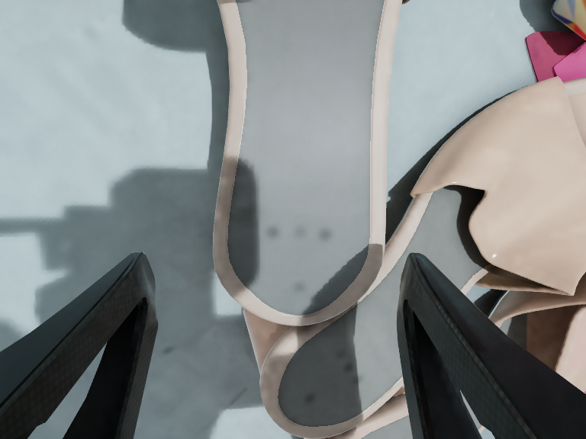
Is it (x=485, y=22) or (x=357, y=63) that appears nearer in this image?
(x=357, y=63)

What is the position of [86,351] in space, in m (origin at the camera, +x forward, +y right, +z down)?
(0.074, -0.040, 0.026)

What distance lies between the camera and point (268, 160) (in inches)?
4.60

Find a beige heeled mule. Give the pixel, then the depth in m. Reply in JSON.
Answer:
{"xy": [329, 164], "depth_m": 0.117}

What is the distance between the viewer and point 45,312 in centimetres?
17.8

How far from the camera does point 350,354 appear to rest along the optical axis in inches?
6.03

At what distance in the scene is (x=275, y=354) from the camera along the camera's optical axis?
0.144 metres

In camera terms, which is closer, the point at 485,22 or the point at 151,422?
the point at 485,22

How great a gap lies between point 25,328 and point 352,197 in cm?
16.6

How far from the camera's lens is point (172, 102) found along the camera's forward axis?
161 millimetres

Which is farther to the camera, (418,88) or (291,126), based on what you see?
(418,88)

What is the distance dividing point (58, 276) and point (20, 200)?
1.45 inches

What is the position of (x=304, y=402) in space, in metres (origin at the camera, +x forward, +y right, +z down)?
(0.153, 0.004, 0.073)

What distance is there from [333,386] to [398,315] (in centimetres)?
6.6

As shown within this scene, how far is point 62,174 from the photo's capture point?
0.162 metres

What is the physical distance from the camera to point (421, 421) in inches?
3.48

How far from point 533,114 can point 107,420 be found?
19.9 centimetres

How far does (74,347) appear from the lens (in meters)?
0.070
